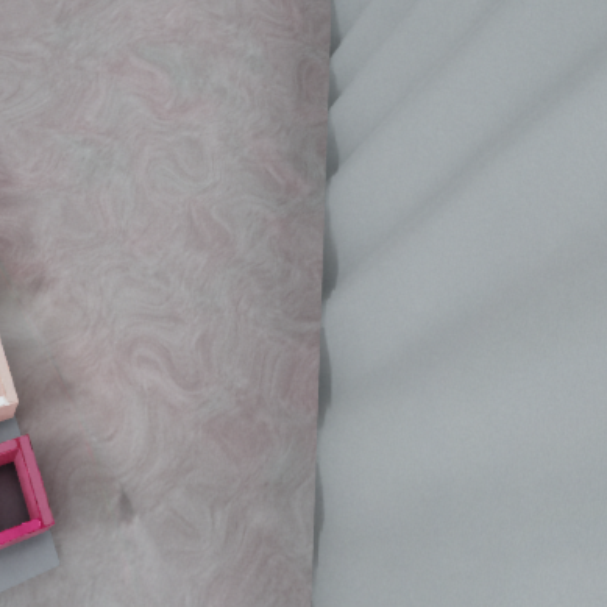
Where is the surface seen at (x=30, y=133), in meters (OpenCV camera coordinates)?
(-0.258, -0.161, 0.635)

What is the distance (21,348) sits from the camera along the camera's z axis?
564mm

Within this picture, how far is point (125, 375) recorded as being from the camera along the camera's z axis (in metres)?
0.59

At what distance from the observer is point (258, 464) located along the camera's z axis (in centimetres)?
61.6

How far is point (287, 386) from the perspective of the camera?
2.149 ft

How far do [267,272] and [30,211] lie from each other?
0.750 feet

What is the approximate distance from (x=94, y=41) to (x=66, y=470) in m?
0.43

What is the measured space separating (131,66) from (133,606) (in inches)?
19.96

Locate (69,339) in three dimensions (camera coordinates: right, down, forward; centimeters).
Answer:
(-19.6, 2.8, 58.4)

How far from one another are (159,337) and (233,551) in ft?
0.61

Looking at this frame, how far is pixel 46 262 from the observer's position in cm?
59.8

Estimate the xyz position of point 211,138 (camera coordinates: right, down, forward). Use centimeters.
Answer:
(-9.9, -17.7, 72.3)

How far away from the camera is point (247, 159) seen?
2.402ft

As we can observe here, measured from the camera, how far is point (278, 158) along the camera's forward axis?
75.1 centimetres

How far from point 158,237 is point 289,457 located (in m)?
0.23

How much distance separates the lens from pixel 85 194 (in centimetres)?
63.7

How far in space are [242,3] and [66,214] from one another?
1.229 ft

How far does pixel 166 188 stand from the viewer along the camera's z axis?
0.68m
